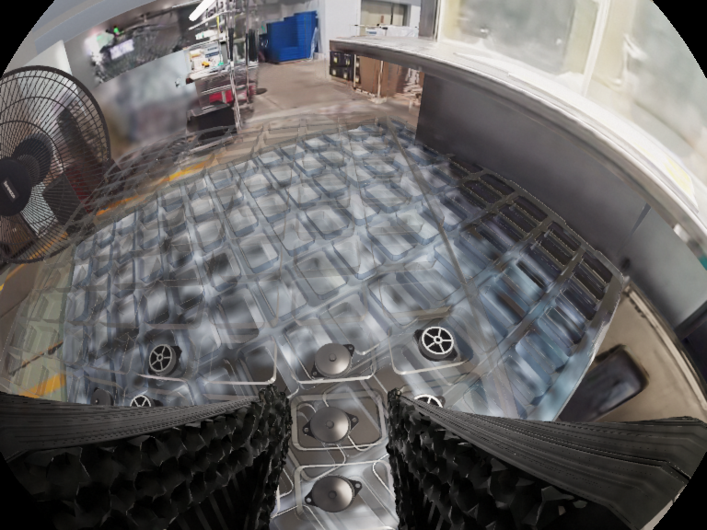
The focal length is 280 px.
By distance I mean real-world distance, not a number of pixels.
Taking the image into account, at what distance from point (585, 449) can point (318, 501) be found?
116mm

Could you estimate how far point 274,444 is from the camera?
60mm

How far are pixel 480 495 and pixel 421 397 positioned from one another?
10.9 cm

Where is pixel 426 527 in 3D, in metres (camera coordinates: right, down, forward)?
(0.015, 0.054, 0.037)

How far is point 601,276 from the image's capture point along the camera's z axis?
0.204 metres

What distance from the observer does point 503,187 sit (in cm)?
28.8

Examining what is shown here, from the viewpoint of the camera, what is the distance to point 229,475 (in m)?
0.034

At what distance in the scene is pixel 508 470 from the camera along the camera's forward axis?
17mm

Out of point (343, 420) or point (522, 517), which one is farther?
point (343, 420)

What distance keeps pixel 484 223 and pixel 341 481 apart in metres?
0.242

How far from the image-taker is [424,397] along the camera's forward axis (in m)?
0.118

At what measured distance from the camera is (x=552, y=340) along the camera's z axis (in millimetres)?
161

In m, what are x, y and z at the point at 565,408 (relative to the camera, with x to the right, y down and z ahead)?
(0.339, 0.229, 0.305)

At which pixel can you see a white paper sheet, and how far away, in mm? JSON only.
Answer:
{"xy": [618, 133], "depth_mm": 105}

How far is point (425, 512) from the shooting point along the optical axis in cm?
4.1

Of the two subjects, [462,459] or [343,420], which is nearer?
[462,459]

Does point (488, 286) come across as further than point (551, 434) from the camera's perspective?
Yes

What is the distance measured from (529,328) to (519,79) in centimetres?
18.8
